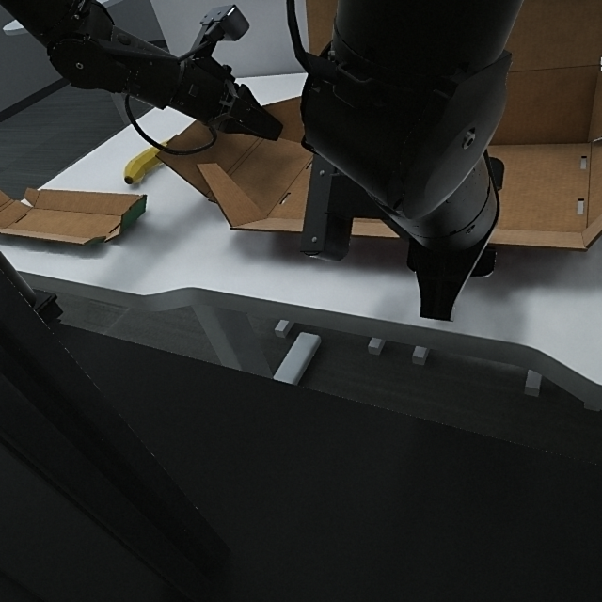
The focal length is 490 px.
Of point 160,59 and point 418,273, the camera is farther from point 160,59.
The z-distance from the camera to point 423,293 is 32.3 cm.
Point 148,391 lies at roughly 37.7 cm from the camera.
